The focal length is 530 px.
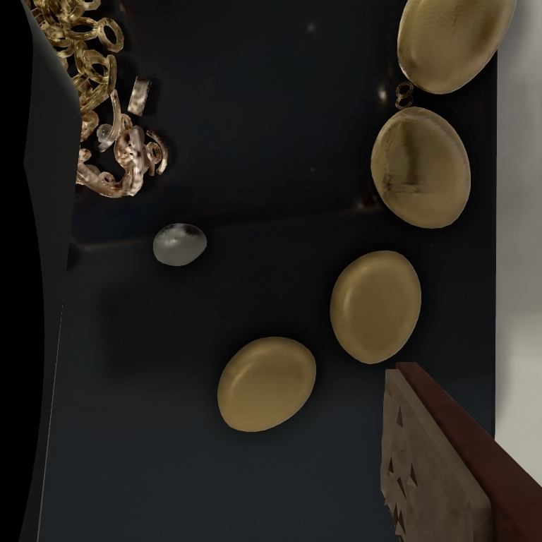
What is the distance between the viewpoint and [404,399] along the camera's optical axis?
76 millimetres

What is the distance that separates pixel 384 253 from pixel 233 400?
0.161 feet

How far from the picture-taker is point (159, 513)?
0.142 m

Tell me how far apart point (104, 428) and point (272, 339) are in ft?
0.170

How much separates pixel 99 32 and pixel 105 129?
2.0 centimetres

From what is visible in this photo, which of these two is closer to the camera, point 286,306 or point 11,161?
point 11,161

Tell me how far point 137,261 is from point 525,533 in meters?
0.100

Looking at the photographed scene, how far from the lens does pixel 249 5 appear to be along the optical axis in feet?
0.371

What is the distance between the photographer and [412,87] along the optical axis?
11.2 cm

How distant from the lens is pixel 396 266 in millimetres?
116

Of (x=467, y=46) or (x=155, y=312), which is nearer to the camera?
(x=467, y=46)

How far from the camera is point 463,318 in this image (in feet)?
0.419

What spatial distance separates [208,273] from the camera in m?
0.127

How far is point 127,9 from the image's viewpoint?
114 mm

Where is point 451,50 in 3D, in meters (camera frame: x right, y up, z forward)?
(0.036, 0.045, 0.106)

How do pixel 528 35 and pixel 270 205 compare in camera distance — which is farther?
pixel 528 35

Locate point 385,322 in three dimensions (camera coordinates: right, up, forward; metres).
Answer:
(0.026, -0.012, 0.119)

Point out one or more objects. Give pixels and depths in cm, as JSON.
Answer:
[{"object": "rose gold jewelry", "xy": [126, 161], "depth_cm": 11.6}, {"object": "gold oval jewelry", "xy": [430, 37], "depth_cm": 10.6}]
